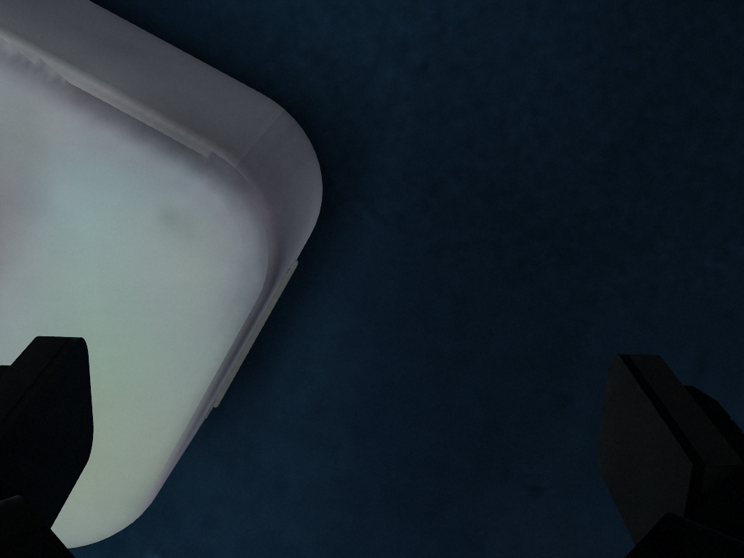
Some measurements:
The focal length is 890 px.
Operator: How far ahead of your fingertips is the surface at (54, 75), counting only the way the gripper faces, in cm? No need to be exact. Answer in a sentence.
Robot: Measured along the approach axis, the fingertips are short of the surface at (54, 75) by 11cm.
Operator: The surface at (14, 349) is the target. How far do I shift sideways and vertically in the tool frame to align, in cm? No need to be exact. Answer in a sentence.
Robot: Aligning the claw with the surface at (14, 349) in the gripper frame takes 10cm left and 4cm down.
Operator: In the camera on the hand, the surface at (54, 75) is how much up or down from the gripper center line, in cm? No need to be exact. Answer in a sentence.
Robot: To bring the jaws onto the surface at (54, 75) vertically in the wrist view, the gripper should travel 4cm up.
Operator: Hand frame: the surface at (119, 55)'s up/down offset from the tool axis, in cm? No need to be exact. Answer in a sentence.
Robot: In the wrist camera image, the vertical offset of the surface at (119, 55) from the gripper's pointing line is 4cm up.
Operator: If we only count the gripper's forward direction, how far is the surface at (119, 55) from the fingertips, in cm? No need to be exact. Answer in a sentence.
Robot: The along-axis distance from the fingertips to the surface at (119, 55) works out to 15cm.
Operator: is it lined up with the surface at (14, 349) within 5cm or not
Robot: No.
